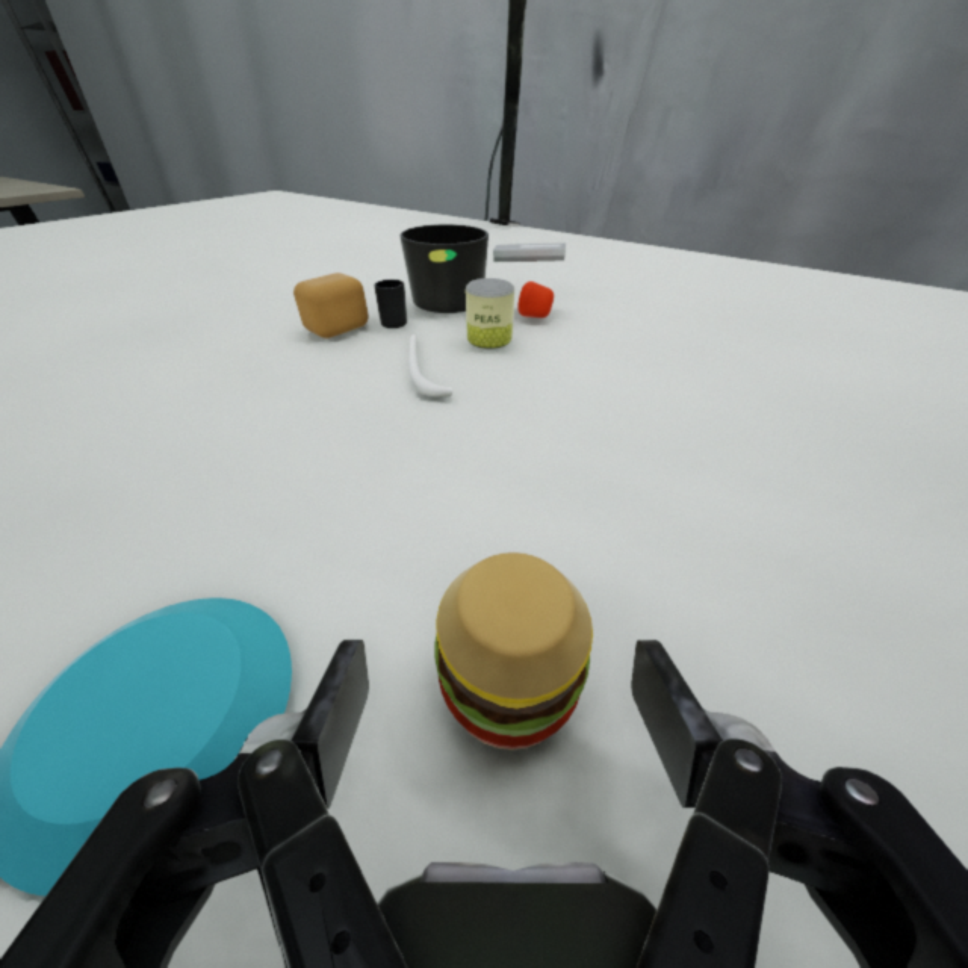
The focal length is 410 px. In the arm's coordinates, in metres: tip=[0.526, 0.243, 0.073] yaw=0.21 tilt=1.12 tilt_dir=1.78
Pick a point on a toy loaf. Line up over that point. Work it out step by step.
Toy loaf: pixel (333, 292)
Where the gripper would land: (496, 673)
Error right in the picture ≈ -0.145 m
Error up in the picture ≈ 0.327 m
Picture right, in the arm's axes = (cos(yaw), sin(yaw)) = (cos(0.21), sin(0.21)) = (0.978, 0.208)
Picture up, in the arm's axes = (-sin(yaw), cos(yaw)) = (-0.208, 0.978)
Move = error right × picture right + error up × picture up = -0.145 × (0.978, 0.208) + 0.327 × (-0.208, 0.978) = (-0.210, 0.290) m
New position = tip + move = (0.526, 0.243) + (-0.210, 0.290) = (0.316, 0.533) m
Distance to move = √((-0.210)² + 0.290²) = 0.358 m
Lined up before moving (within 0.02 m)? 0.358 ≥ 0.02, so no
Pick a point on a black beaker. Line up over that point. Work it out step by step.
Black beaker: pixel (395, 309)
Where the gripper would land: (496, 673)
Error right in the picture ≈ -0.094 m
Error up in the picture ≈ 0.347 m
Picture right, in the arm's axes = (cos(yaw), sin(yaw)) = (cos(0.21), sin(0.21)) = (0.978, 0.208)
Picture up, in the arm's axes = (-sin(yaw), cos(yaw)) = (-0.208, 0.978)
Move = error right × picture right + error up × picture up = -0.094 × (0.978, 0.208) + 0.347 × (-0.208, 0.978) = (-0.164, 0.320) m
New position = tip + move = (0.526, 0.243) + (-0.164, 0.320) = (0.362, 0.563) m
Distance to move = √((-0.164)² + 0.320²) = 0.360 m
Lined up before moving (within 0.02 m)? 0.360 ≥ 0.02, so no
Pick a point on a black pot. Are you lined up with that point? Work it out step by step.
Black pot: pixel (439, 247)
Where the gripper would land: (496, 673)
Error right in the picture ≈ -0.050 m
Error up in the picture ≈ 0.383 m
Picture right, in the arm's axes = (cos(yaw), sin(yaw)) = (cos(0.21), sin(0.21)) = (0.978, 0.208)
Picture up, in the arm's axes = (-sin(yaw), cos(yaw)) = (-0.208, 0.978)
Move = error right × picture right + error up × picture up = -0.050 × (0.978, 0.208) + 0.383 × (-0.208, 0.978) = (-0.129, 0.364) m
New position = tip + move = (0.526, 0.243) + (-0.129, 0.364) = (0.397, 0.607) m
Distance to move = √((-0.129)² + 0.364²) = 0.386 m
Lined up (within 0.02 m)? 0.386 ≥ 0.02, so no
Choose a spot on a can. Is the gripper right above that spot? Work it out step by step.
Can: pixel (492, 307)
Where the gripper would land: (496, 673)
Error right in the picture ≈ 0.001 m
Error up in the picture ≈ 0.298 m
Picture right, in the arm's axes = (cos(yaw), sin(yaw)) = (cos(0.21), sin(0.21)) = (0.978, 0.208)
Picture up, in the arm's axes = (-sin(yaw), cos(yaw)) = (-0.208, 0.978)
Move = error right × picture right + error up × picture up = 0.001 × (0.978, 0.208) + 0.298 × (-0.208, 0.978) = (-0.061, 0.292) m
New position = tip + move = (0.526, 0.243) + (-0.061, 0.292) = (0.465, 0.535) m
Distance to move = √((-0.061)² + 0.292²) = 0.298 m
Lined up (within 0.02 m)? 0.298 ≥ 0.02, so no
